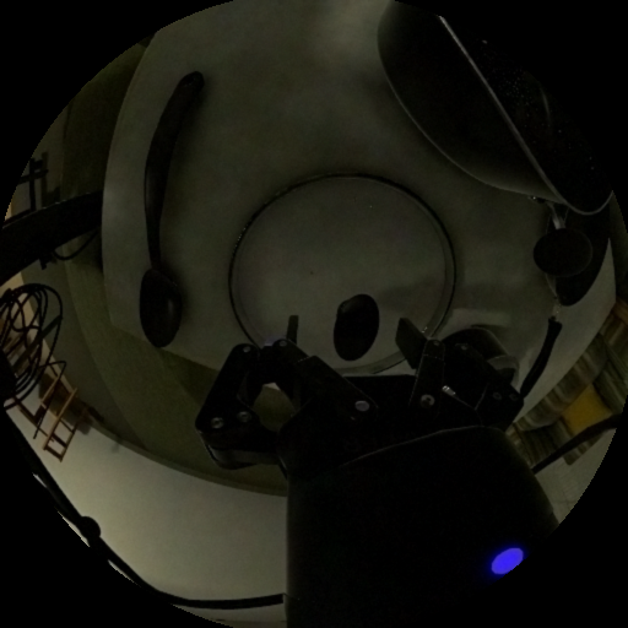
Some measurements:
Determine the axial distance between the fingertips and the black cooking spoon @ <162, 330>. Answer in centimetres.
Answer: The black cooking spoon @ <162, 330> is 5.0 centimetres ahead.
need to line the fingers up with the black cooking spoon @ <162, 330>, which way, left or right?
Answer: Left for the black cooking spoon @ <162, 330>.
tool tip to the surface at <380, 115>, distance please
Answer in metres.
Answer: Distance is 0.178 metres.
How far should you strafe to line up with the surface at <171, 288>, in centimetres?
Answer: 18.4 centimetres to the left, roughly.
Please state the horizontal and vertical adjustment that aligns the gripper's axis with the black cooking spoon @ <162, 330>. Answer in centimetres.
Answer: Aligning the claw with the black cooking spoon @ <162, 330> in the gripper's frame takes 20.8 centimetres to the left and 3.5 centimetres down.
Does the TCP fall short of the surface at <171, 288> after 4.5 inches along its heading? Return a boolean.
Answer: false
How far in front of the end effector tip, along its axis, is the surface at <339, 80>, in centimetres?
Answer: 2.4 centimetres.
